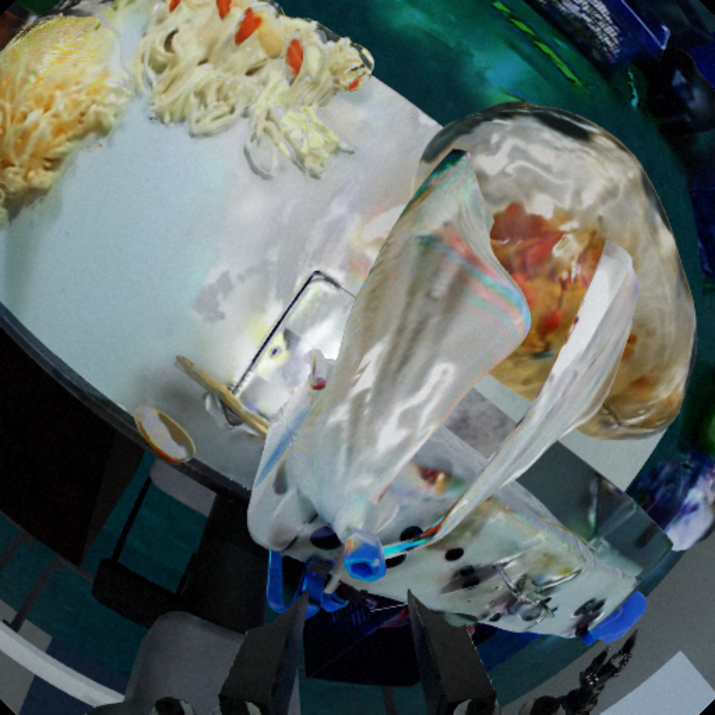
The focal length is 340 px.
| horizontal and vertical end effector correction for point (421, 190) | 36 millimetres to the right, 184 millimetres up |
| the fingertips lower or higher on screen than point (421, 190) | lower |
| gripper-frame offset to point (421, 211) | 32 millimetres to the right, 163 millimetres up, 48 millimetres forward |
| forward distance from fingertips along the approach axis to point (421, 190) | 59 millimetres |
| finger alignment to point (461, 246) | 47 millimetres to the right, 139 millimetres up |
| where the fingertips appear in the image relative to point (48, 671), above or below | above |
